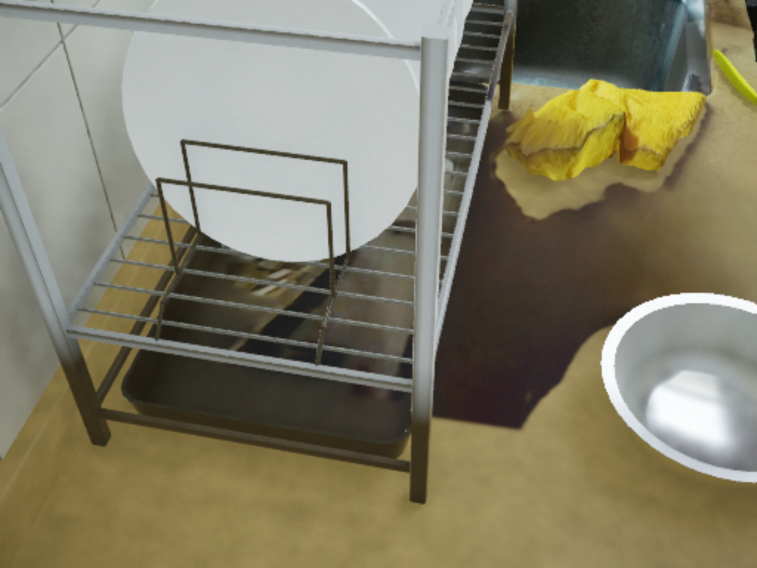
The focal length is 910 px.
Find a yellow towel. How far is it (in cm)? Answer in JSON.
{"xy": [556, 153], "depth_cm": 86.4}
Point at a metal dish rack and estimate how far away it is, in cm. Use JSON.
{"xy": [432, 317], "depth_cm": 49.9}
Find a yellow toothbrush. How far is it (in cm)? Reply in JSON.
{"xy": [751, 93], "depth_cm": 97.9}
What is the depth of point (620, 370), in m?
0.673
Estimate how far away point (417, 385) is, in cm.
54.3
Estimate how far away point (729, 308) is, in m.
0.696
